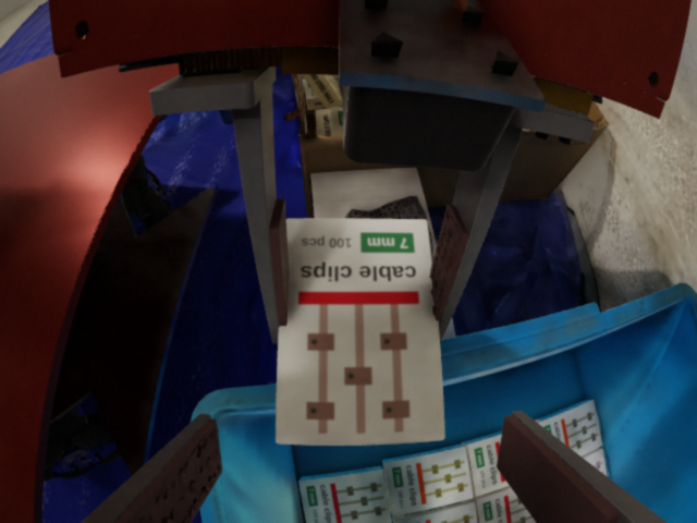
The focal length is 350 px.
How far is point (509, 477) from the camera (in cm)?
8.3
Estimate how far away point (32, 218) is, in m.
0.190
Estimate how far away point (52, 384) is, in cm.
14.8
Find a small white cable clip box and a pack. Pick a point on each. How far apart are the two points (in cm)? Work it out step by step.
Small white cable clip box: pixel (373, 329), depth ~ 13.2 cm
Pack: pixel (435, 488), depth ~ 33.0 cm
Offset in the image plane ~ 24.4 cm
Depth offset = 33.0 - 13.2 = 19.8 cm
Straight-line distance = sqrt(offset in the image plane**2 + depth offset**2) = sqrt(24.4**2 + 19.8**2) = 31.4 cm
